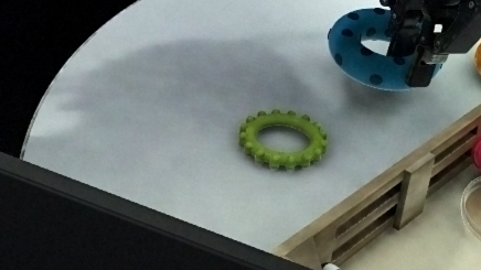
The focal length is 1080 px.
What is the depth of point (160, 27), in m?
0.943
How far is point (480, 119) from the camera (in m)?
0.811
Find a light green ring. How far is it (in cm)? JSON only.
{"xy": [276, 161], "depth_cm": 79.2}
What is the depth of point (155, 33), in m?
0.933
